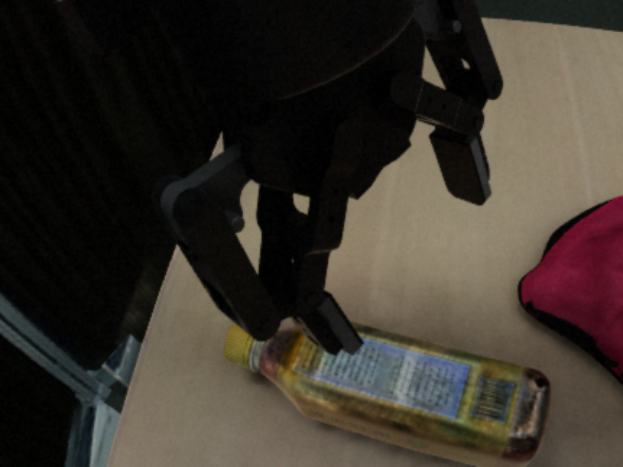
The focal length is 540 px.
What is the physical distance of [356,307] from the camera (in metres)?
0.411

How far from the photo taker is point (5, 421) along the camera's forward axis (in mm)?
702

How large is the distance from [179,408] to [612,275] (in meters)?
0.325

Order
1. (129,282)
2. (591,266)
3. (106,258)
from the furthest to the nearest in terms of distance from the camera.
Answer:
1. (129,282)
2. (106,258)
3. (591,266)

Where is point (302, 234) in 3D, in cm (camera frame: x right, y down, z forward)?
(-0.3, 0.0, 17.7)

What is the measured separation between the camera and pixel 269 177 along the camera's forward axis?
0.162 metres

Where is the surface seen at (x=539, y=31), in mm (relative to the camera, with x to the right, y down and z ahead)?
(272, -249, 588)

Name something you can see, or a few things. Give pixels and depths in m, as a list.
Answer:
- plastic bottle (450, 415): 0.291 m

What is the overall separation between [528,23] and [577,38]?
0.064 meters

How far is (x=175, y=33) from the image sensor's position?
13.7 cm

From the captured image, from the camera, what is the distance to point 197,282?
44.6 centimetres

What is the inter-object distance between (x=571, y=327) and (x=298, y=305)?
255 mm

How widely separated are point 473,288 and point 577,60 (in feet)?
1.096

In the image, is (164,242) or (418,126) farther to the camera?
(164,242)

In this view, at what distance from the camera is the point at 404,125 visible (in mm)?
190

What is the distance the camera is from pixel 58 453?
2.706 ft

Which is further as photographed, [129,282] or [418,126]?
[129,282]

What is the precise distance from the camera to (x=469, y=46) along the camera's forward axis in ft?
0.648
